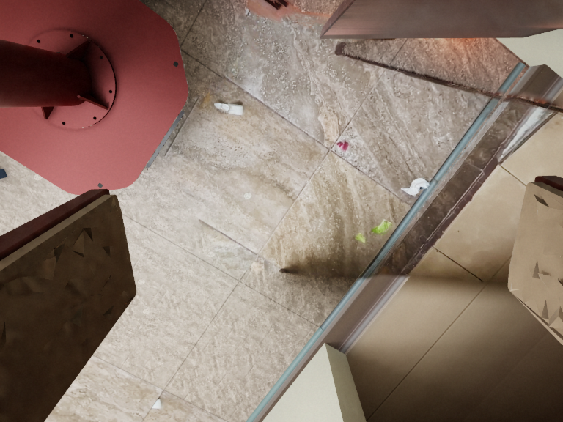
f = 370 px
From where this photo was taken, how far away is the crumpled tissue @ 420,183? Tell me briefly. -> About 1.34 metres from the camera.
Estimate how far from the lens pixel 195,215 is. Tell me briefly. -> Somewhere near 1.37 metres.
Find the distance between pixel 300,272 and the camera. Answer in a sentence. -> That's 1.45 metres.
